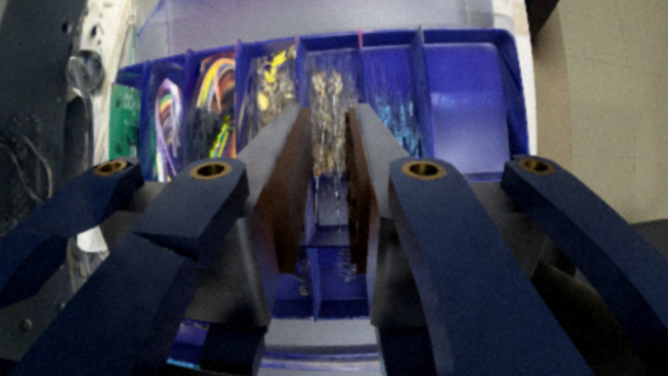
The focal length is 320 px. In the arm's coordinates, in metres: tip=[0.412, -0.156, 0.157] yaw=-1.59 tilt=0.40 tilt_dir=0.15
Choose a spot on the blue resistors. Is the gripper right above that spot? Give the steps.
Blue resistors: pixel (402, 124)
Spot straight below the gripper: (341, 147)
Offset right in the picture ≈ 0.034 m
Offset up in the picture ≈ 0.013 m
Picture right, in the arm's axes = (cos(yaw), sin(yaw)) = (cos(-1.59), sin(-1.59)) = (-0.019, -1.000)
Picture up, in the arm's axes = (-sin(yaw), cos(yaw)) = (1.000, -0.019)
Move = offset right · picture right + offset up · picture up = 0.034 · (-0.019, -1.000) + 0.013 · (1.000, -0.019) = (0.012, -0.034) m
New position = tip + move = (0.412, -0.156) + (0.012, -0.034) = (0.424, -0.190) m
Distance to move = √(0.012² + (-0.034)²) = 0.036 m
Lined up (within 0.02 m)? 0.036 ≥ 0.02, so no
